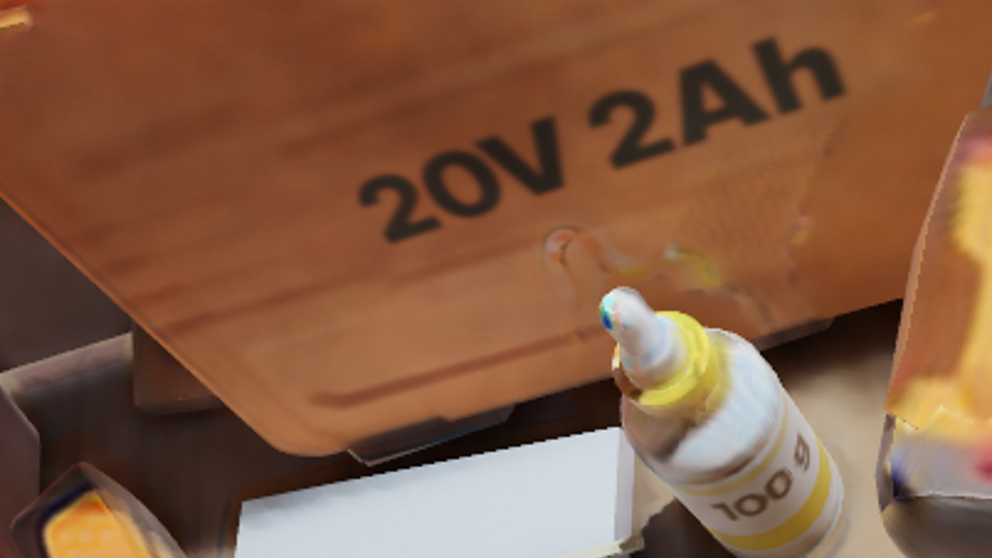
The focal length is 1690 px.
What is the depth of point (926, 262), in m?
0.289
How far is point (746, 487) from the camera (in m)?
0.467
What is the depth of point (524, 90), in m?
0.431
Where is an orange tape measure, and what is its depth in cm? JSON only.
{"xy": [65, 539], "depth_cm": 55.2}
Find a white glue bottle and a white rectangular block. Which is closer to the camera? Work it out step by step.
White glue bottle: at (739, 423), depth ~ 44.8 cm
White rectangular block: at (457, 517), depth ~ 55.1 cm
Compare the depths: 44.8 < 55.1
Closer to the camera: white glue bottle
